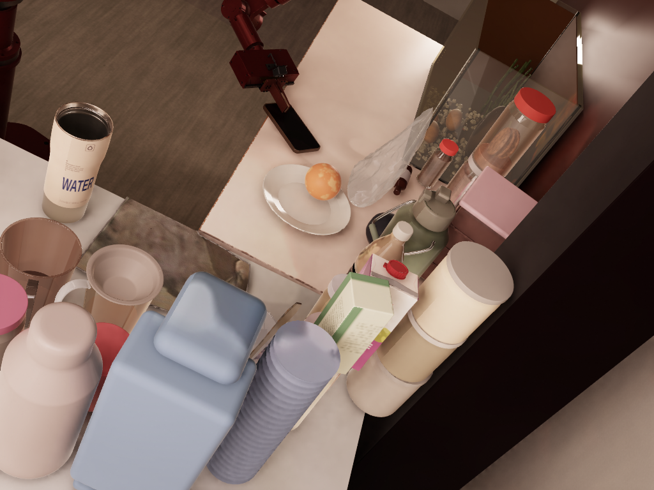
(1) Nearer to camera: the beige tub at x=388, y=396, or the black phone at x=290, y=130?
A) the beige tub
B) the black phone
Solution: A
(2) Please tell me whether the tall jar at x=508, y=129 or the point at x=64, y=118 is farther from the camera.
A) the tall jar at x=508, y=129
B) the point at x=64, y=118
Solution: A
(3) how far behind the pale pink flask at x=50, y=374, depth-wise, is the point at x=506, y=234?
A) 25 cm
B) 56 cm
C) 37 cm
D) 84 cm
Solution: B
